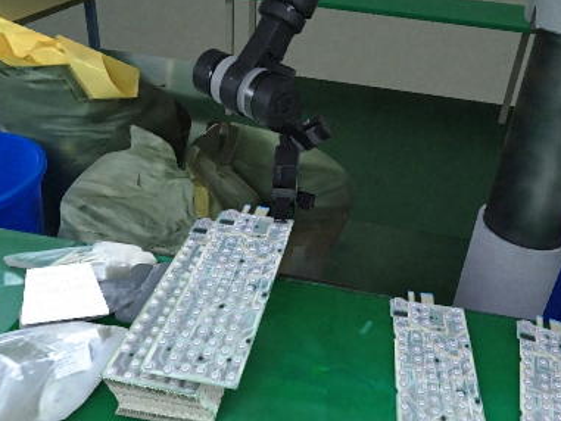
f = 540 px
What distance is the whitish keypad sheet at (198,323) from the camera at? Tell me briefly.
In this image, the depth of the whitish keypad sheet at (198,323) is roughly 73cm.
What distance is point (536,58) from the camera at? Tell me briefly.
In this image, the depth of point (536,58) is roughly 84cm.
What distance is the translucent plastic bag at (3,381) from the camera at? Tell me briefly.
In this image, the depth of the translucent plastic bag at (3,381) is roughly 74cm.
What distance is point (122,71) from the camera at? Tell me briefly.
In this image, the depth of point (122,71) is roughly 164cm.
What distance is point (40,125) from the camera at? Tell me briefly.
In this image, the depth of point (40,125) is roughly 173cm.
What distance is point (271,161) from the camera at? Tell me briefly.
In this image, the depth of point (271,161) is roughly 180cm.
Compare the depth of point (87,386) and point (320,122). Which is farther? Tell me briefly.
In this photo, of point (87,386) and point (320,122), the more distant one is point (320,122).
What's the camera depth reading for point (12,392)? Tell me briefly.
The camera sees point (12,392) at a depth of 74cm.
